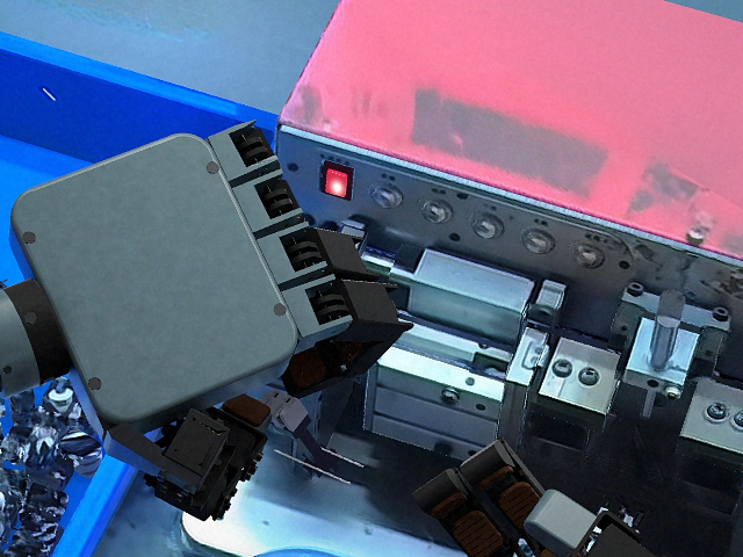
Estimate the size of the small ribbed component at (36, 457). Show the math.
Actual span ≈ 2.9 cm
Endpoints: (28, 474), (51, 428)
Apparent span = √((51 − 28)² + (474 − 428)²) = 51 px
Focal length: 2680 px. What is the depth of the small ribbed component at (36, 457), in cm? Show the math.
Distance from the camera = focal length × actual span ÷ apparent span = 2680 × 2.9 ÷ 51 = 152.4 cm
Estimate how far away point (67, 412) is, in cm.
151.3
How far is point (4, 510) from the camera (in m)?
1.456
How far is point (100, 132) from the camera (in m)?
1.637
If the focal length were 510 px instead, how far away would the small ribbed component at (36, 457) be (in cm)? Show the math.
Distance from the camera = focal length × actual span ÷ apparent span = 510 × 2.9 ÷ 51 = 29.0 cm
